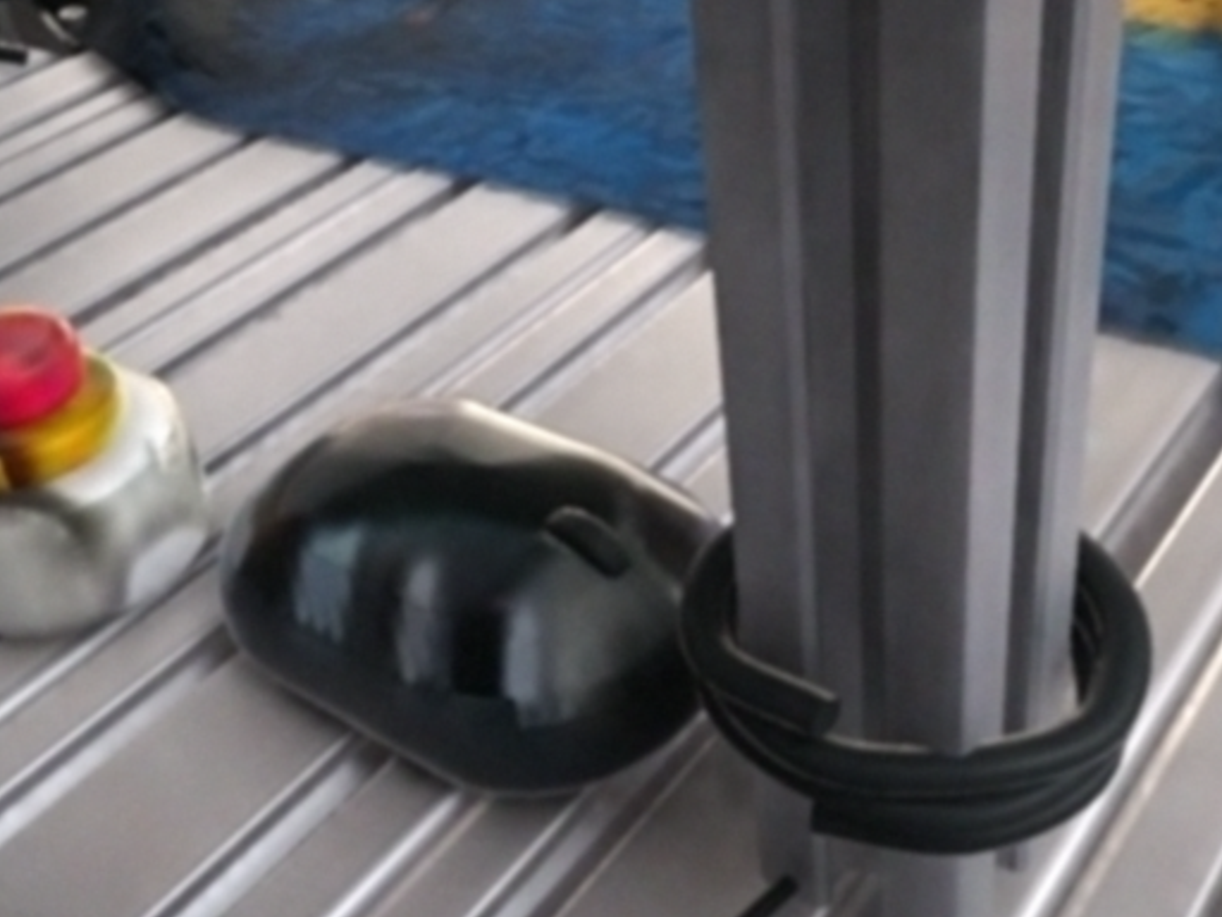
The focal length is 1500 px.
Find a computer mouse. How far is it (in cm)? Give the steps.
Location: (504, 531)
Opposite edges: (409, 756), (541, 427)
Span in the image = sqrt((541 - 409)**2 + (756 - 427)**2) = 354 px
Physical span ~ 5.6 cm
Distance = focal length * physical span / span in the image = 1500 * 5.6 / 354 = 23.7 cm
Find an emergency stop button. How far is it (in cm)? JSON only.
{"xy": [44, 497], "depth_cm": 25.2}
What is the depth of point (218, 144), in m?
0.437
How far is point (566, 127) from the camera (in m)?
0.412
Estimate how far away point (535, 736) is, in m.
0.210
